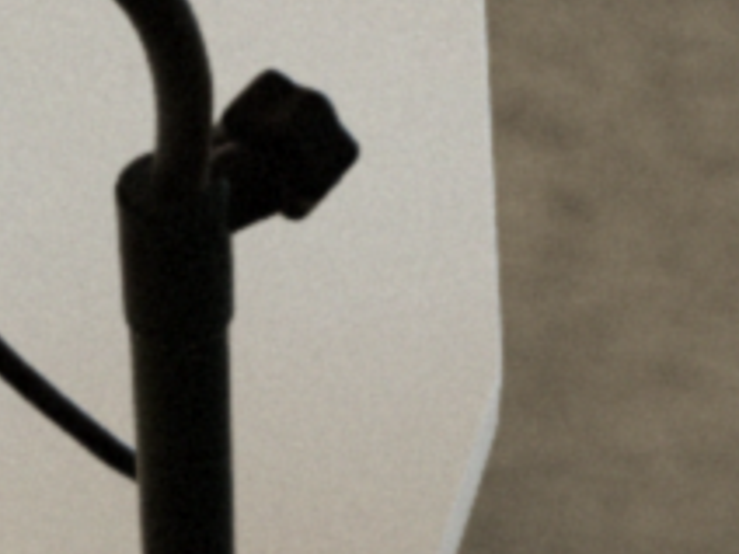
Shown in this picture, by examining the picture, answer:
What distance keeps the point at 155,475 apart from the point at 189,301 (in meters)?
0.048

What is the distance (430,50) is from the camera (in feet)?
3.630

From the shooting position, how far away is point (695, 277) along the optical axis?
2183 millimetres

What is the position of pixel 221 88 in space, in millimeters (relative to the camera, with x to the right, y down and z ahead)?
(-50, -63, 1085)

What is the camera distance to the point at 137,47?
3.613 ft

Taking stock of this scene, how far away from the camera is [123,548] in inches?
36.14

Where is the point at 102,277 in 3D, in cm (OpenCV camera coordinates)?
(-8.3, 0.0, 100.8)

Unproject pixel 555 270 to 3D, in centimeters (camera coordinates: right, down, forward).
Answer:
(12.6, -0.5, 218.3)

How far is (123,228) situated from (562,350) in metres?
1.543

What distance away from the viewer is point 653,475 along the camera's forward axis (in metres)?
2.033

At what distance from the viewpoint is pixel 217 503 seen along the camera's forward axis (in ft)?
2.076

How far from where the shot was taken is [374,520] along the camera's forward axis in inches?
36.63

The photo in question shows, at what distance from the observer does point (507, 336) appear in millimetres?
2129

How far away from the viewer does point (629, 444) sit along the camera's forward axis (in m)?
2.054
